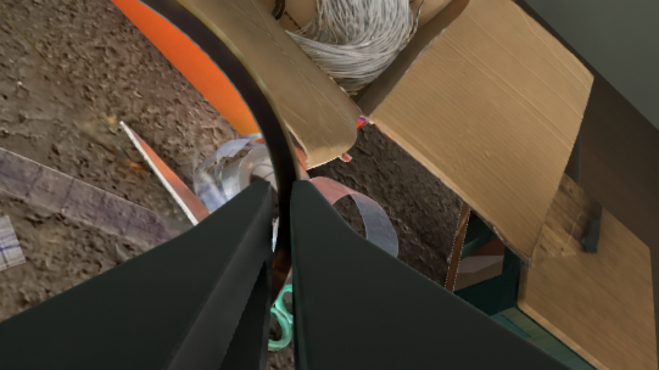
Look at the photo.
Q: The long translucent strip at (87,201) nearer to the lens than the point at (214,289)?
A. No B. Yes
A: A
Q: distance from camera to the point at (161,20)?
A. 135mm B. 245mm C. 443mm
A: C
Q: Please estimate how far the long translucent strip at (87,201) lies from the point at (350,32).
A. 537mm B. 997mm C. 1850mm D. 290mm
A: D
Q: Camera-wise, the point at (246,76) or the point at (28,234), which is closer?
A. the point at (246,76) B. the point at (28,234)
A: A
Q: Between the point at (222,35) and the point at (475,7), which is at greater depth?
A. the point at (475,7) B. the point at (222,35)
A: A
